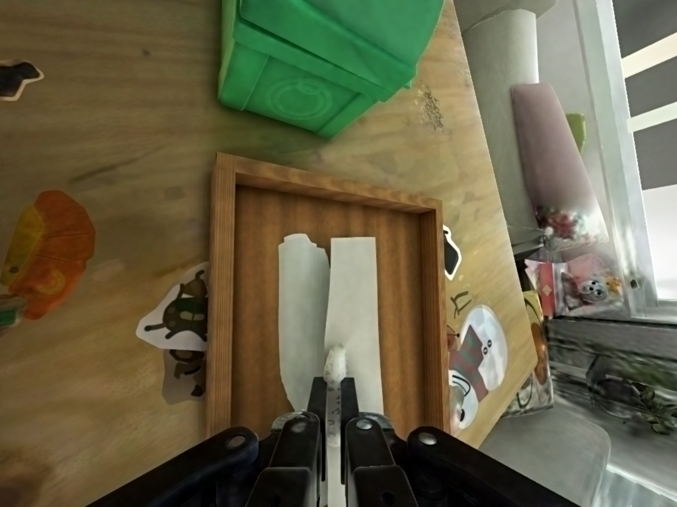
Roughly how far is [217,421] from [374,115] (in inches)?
8.58

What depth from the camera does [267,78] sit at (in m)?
0.121

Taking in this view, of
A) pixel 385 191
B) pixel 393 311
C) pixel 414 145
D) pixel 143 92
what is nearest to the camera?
pixel 143 92

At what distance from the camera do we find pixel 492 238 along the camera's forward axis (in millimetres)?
282

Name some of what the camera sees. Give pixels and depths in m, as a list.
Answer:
- wooden tray wall (441, 410): 0.185 m
- flowered pillow (574, 193): 1.006 m
- plush toy (586, 289): 1.187 m
- potted plant (622, 390): 1.174 m

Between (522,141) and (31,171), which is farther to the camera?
(522,141)

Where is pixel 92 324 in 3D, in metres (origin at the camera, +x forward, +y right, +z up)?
(0.108, -0.105, -0.030)

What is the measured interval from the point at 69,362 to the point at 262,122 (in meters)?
0.148

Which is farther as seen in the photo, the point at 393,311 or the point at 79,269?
the point at 393,311

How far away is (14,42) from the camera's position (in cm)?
10.1

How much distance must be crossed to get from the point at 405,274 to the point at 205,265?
0.451 ft

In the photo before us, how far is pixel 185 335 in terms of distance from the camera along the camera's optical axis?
12.5cm

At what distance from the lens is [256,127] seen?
0.150 m

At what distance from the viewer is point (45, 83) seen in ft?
0.344

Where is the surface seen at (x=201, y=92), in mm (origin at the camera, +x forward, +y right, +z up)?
(136, -73, 87)

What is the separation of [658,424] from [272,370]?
1.819 meters

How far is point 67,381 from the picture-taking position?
10.3 cm

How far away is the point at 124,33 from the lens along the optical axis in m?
0.120
